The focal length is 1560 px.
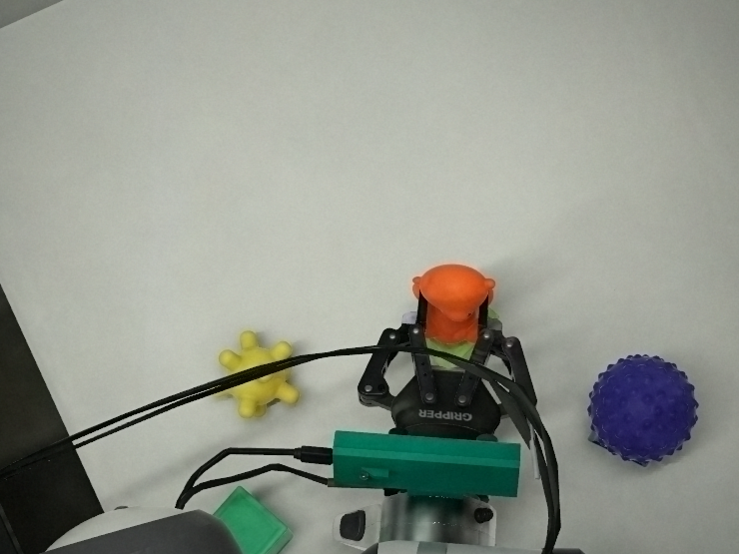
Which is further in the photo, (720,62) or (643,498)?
(720,62)

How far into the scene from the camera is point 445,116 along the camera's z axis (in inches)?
55.66

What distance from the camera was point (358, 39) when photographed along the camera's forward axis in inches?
56.67

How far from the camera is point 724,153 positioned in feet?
4.58

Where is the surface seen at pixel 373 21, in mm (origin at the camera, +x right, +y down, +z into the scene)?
(4, -236, 1444)

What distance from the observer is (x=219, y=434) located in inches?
52.36

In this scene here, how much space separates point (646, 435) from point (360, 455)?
24.5 centimetres

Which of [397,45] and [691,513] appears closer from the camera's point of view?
[691,513]

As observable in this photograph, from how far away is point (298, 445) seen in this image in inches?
52.18

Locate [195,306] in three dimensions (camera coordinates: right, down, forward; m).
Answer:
(-0.152, 0.026, 1.365)

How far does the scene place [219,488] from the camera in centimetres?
131.6

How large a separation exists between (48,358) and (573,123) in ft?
1.67

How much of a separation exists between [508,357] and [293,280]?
247 mm

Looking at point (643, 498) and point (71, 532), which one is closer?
point (71, 532)

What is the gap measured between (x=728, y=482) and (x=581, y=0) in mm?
461

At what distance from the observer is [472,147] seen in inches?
55.27

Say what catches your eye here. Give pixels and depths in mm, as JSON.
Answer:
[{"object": "purple ball", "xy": [623, 417], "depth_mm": 1198}]

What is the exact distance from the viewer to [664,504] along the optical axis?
130.2 centimetres
